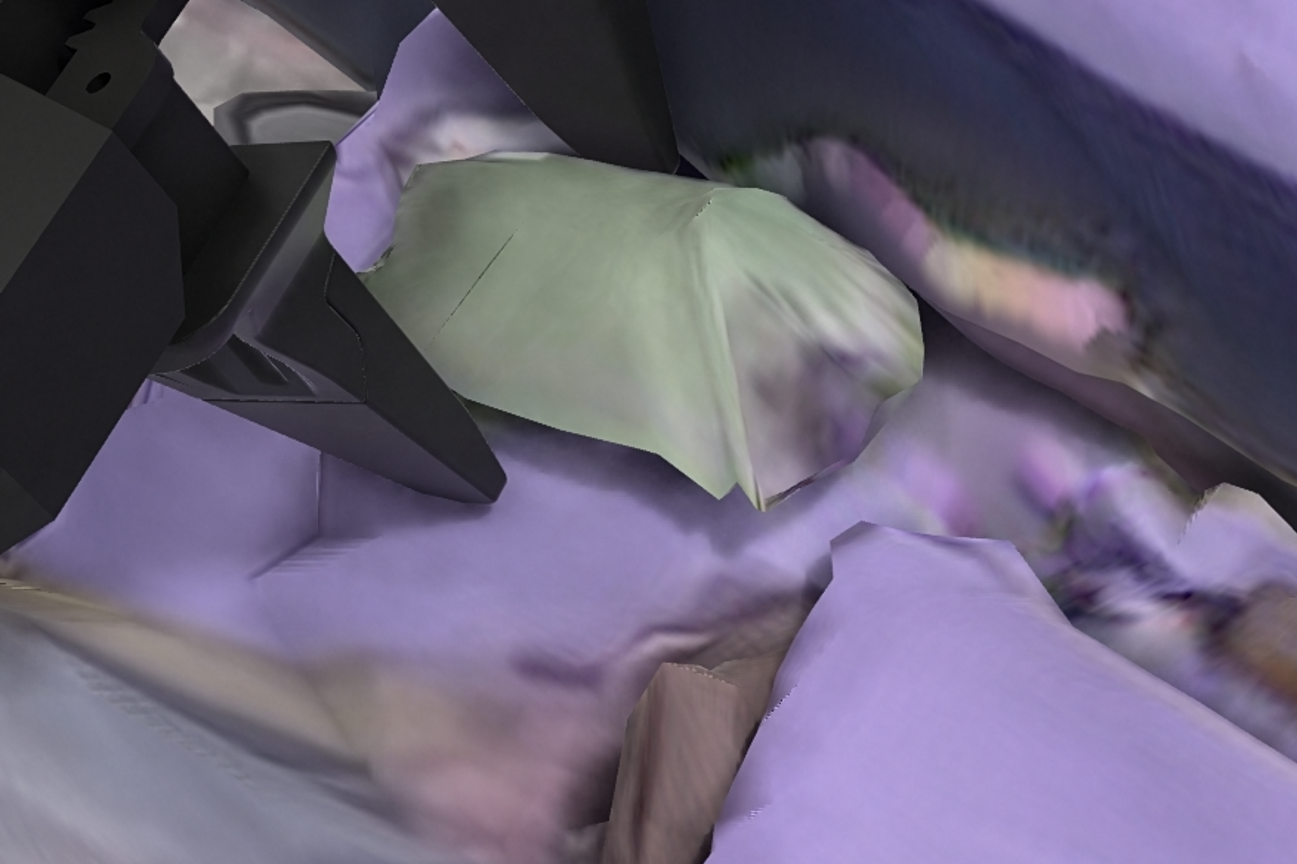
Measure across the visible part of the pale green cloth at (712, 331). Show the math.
Actual span ≈ 7.3 cm
Edge pixels: (397, 206), (899, 406)
Span in pixels = √((899 - 397)² + (406 - 206)²) = 540 px
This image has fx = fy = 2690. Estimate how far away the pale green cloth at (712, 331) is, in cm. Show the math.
Depth = focal length · actual span / span in pixels = 2690 · 7.3 / 540 = 36.4 cm
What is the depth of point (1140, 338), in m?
0.35
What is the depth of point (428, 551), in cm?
34.8
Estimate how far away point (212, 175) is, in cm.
28.3
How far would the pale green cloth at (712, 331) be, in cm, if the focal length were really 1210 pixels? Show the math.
Depth = focal length · actual span / span in pixels = 1210 · 7.3 / 540 = 16.4 cm
